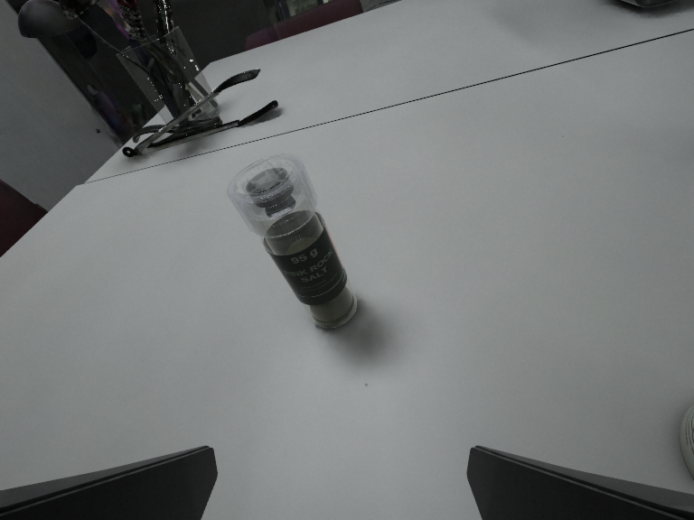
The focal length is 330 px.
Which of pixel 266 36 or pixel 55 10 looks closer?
pixel 55 10

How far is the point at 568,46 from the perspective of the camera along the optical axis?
49.2 centimetres

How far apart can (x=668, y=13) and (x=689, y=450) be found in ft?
2.046

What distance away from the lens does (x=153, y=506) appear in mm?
67

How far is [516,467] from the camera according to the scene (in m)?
0.070

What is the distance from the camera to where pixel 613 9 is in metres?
0.538

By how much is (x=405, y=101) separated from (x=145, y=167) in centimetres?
50.1

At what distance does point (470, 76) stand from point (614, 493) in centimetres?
58.9

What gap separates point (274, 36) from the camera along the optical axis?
1.213 meters

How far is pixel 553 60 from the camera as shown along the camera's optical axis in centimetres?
47.6

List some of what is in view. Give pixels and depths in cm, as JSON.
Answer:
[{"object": "grey ladle", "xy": [29, 19], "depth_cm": 50.5}, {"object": "clear spice shaker", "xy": [280, 203], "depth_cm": 17.8}]

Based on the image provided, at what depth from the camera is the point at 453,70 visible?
548mm

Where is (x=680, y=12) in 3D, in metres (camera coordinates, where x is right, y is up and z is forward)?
(0.473, 0.351, 0.467)

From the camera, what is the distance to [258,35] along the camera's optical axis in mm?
1210

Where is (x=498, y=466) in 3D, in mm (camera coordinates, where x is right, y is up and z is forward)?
(36, -49, 78)

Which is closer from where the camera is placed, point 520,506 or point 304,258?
point 520,506
